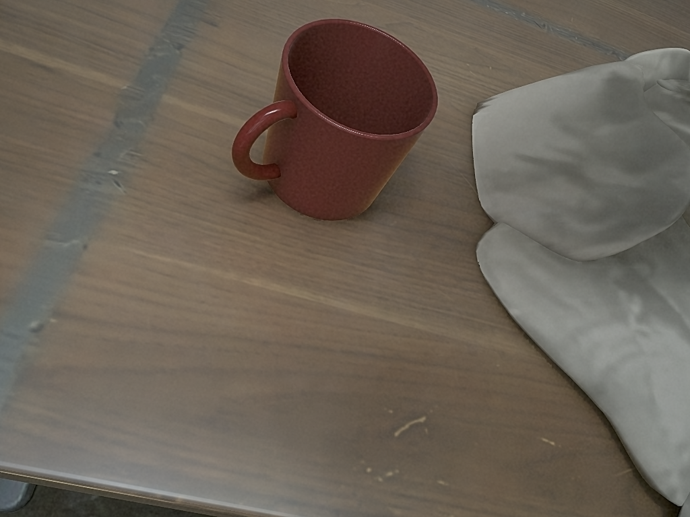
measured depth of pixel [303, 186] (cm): 29.8
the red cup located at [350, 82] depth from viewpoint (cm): 32.7
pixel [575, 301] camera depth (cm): 32.4
